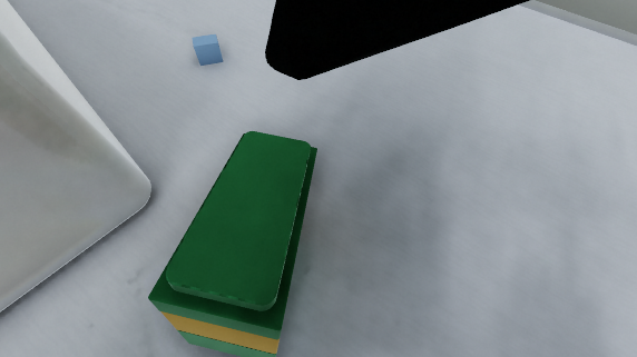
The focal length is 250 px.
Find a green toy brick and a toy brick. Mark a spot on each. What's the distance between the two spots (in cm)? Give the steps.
Green toy brick: pixel (257, 200), depth ~ 7.5 cm
Toy brick: pixel (258, 344), depth ~ 7.0 cm
Gap in the image plane ~ 3.9 cm
Depth gap = 7.5 - 7.0 = 0.5 cm
Distance = sqrt(gap in the image plane**2 + depth gap**2) = sqrt(3.9**2 + 0.5**2) = 3.9 cm
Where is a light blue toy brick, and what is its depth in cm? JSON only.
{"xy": [206, 52], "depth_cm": 16.8}
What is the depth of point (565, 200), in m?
0.137
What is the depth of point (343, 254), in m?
0.117
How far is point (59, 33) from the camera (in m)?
0.185
